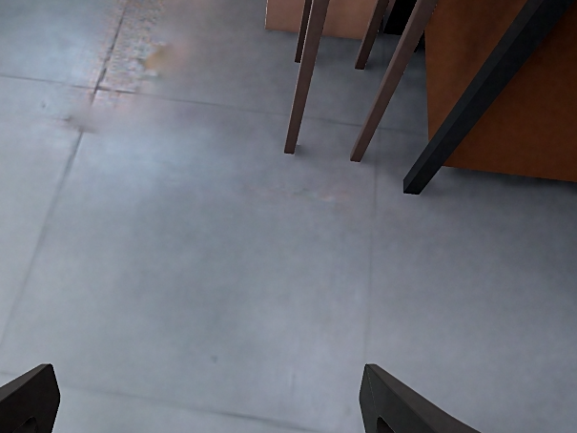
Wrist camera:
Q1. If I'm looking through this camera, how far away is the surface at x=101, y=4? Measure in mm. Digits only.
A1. 1331

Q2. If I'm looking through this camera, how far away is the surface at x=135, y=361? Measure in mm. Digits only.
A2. 839

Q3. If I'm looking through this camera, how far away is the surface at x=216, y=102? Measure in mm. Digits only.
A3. 1201

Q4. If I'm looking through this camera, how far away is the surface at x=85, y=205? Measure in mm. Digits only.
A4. 999

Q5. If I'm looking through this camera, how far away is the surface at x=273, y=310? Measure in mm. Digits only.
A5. 937

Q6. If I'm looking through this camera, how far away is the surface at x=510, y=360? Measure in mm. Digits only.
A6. 959

